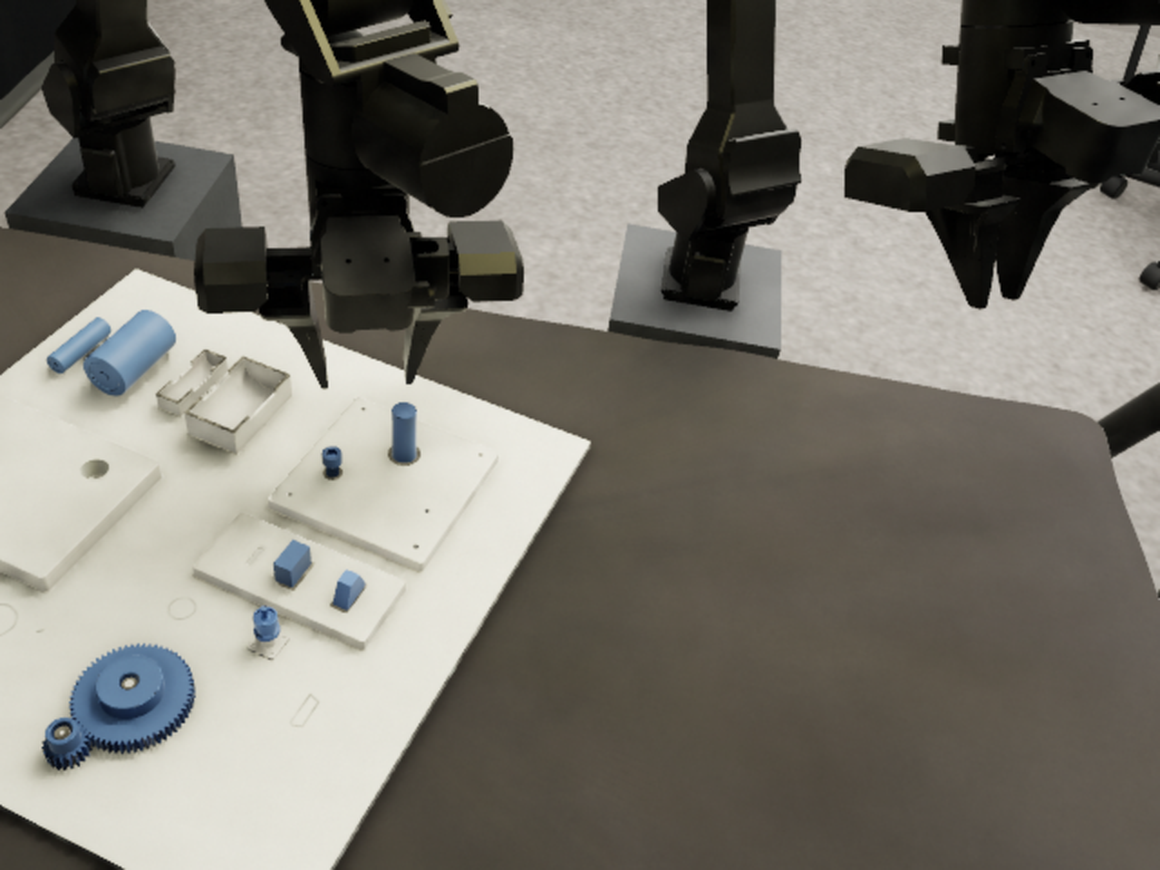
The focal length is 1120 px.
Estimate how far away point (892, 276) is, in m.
2.340
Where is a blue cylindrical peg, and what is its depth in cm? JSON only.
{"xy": [406, 446], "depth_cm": 73.2}
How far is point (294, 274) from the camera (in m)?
0.644
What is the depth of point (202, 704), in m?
0.610
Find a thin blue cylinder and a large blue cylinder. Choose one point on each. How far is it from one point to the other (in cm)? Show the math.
Thin blue cylinder: pixel (58, 361), depth ~ 76.6 cm
Large blue cylinder: pixel (138, 338), depth ~ 76.4 cm
Difference across the image ~ 5.7 cm
Depth difference = 76.6 - 76.4 = 0.2 cm
Total distance = sqrt(difference across the image**2 + depth difference**2) = sqrt(5.7**2 + 0.2**2) = 5.7 cm
